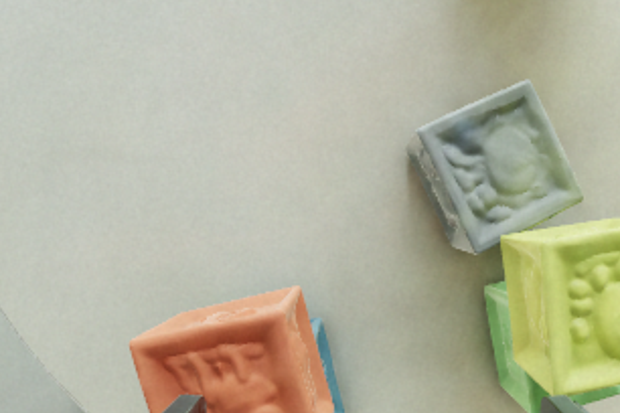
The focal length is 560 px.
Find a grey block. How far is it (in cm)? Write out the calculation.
Pixel: (509, 162)
Edge pixels: (464, 107), (524, 232)
Span in pixels = √((524 - 464)² + (232 - 107)²) = 139 px
Real span ≈ 5.7 cm
Depth = focal length × real span / span in pixels = 560 × 5.7 / 139 = 23.0 cm
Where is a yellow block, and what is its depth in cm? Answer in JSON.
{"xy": [574, 298], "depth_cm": 17.5}
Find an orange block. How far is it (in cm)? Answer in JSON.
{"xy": [252, 403], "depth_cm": 16.8}
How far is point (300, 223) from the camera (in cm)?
27.7
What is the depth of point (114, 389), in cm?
27.4
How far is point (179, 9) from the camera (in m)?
0.274
